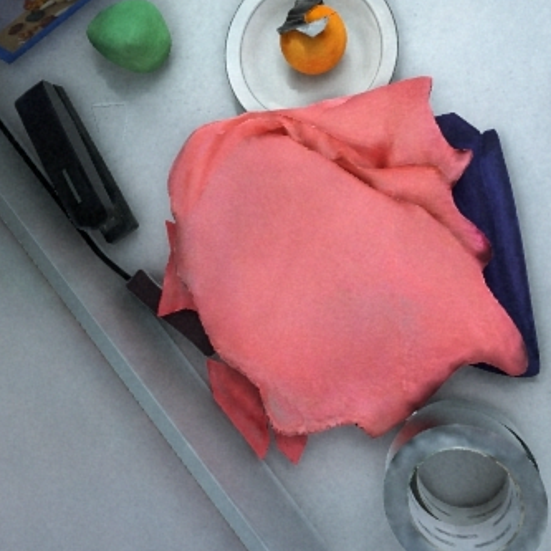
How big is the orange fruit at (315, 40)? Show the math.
Physical span ≈ 6.0 cm
Edges: (288, 13), (337, 62)
Span in pixels = √((337 - 288)² + (62 - 13)²) = 69 px
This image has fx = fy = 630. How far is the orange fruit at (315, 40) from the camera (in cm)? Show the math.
Depth = focal length · physical span / span in pixels = 630 · 6.0 / 69 = 54.8 cm
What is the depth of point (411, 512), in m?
0.463
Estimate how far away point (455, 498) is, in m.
0.549
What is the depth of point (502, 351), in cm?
49.4
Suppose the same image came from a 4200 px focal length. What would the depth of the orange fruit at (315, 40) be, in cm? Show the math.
Depth = focal length · physical span / span in pixels = 4200 · 6.0 / 69 = 365.2 cm
